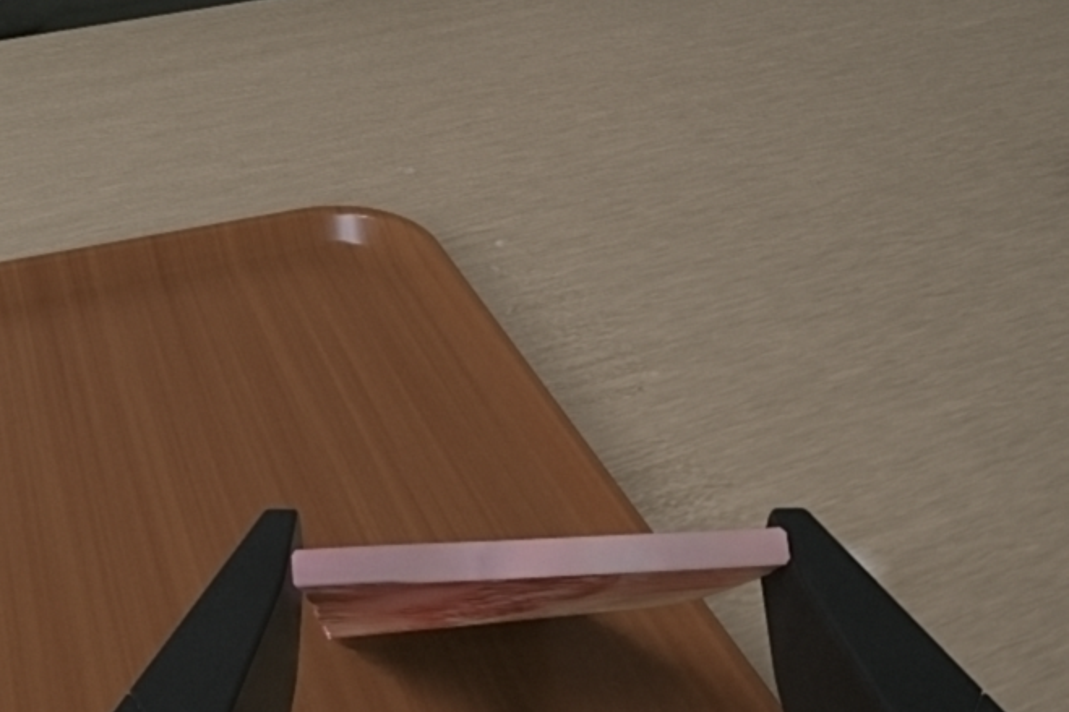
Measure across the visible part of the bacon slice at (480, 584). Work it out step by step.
Real size ≈ 5.5 cm
Opposite edges: (305, 594), (776, 568)
Size in the image = √((776 − 305)² + (594 − 568)²) = 472 px
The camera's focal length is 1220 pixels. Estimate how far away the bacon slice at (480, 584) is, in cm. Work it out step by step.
Distance from the camera = focal length × real size ÷ size in the image = 1220 × 5.5 ÷ 472 = 14.2 cm
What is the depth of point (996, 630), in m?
0.295
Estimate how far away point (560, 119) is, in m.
0.525
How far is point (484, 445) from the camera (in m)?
0.344
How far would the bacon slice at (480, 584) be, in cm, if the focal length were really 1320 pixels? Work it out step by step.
Distance from the camera = focal length × real size ÷ size in the image = 1320 × 5.5 ÷ 472 = 15.4 cm
